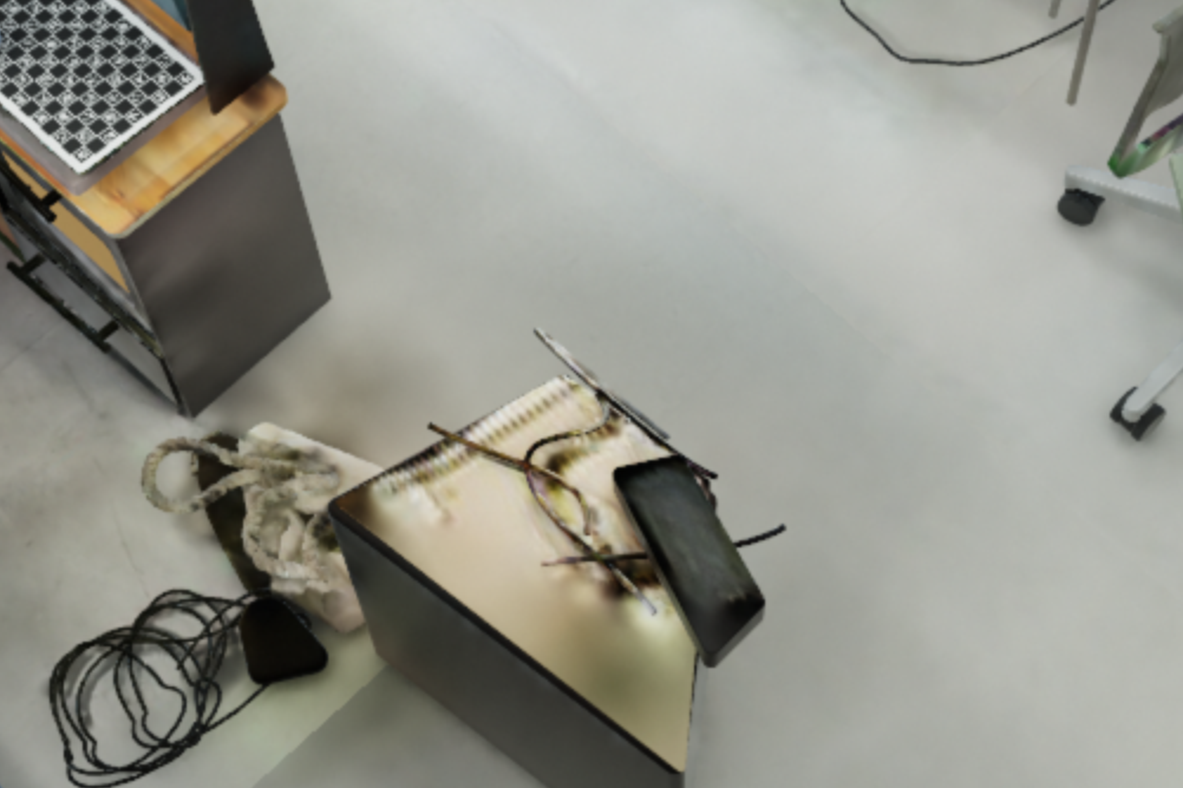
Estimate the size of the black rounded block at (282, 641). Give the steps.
Real span: about 11.5 cm
Endpoints: (272, 597), (291, 679)
Apparent span = sqrt((291 - 272)^2 + (679 - 597)^2) = 84 px
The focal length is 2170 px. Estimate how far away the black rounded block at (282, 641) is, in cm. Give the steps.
Distance = focal length * real span / apparent span = 2170 * 11.5 / 84 = 297.1 cm
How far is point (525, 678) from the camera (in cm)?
246.4
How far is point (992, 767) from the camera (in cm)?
283.2
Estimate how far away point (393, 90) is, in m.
3.396
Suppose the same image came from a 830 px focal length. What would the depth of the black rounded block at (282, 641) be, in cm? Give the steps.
Distance = focal length * real span / apparent span = 830 * 11.5 / 84 = 113.6 cm
